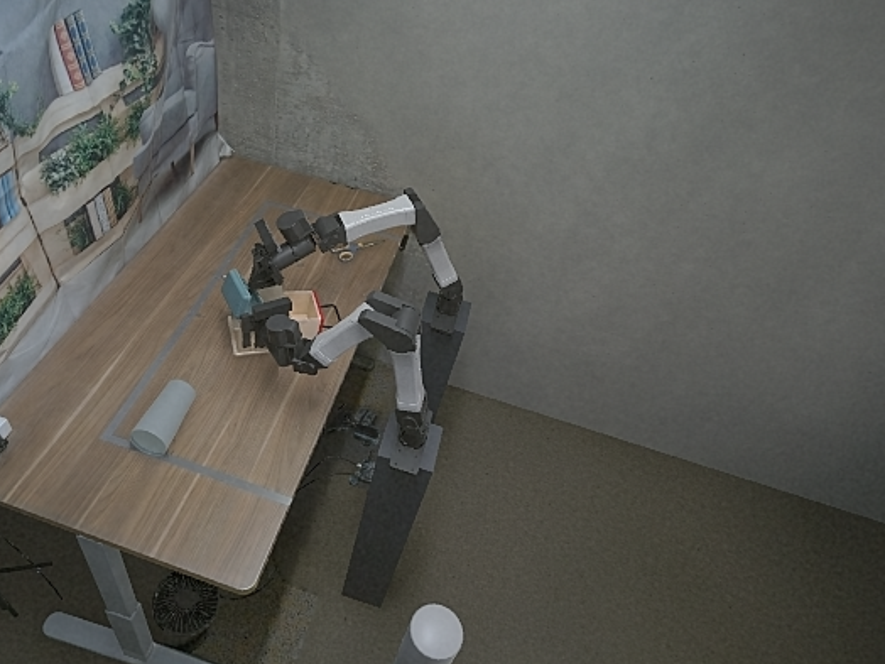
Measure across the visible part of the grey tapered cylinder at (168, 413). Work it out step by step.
True size: about 18.5 cm
Edge pixels: (141, 450), (190, 385)
Size in the image = sqrt((190 - 141)^2 + (450 - 385)^2) = 81 px
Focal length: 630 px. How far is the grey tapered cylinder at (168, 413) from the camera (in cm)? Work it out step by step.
Depth = focal length * true size / size in the image = 630 * 18.5 / 81 = 143.9 cm
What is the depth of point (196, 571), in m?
1.284
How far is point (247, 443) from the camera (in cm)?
150.9
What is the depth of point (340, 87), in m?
2.087
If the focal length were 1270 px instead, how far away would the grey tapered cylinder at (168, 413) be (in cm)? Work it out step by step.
Depth = focal length * true size / size in the image = 1270 * 18.5 / 81 = 290.1 cm
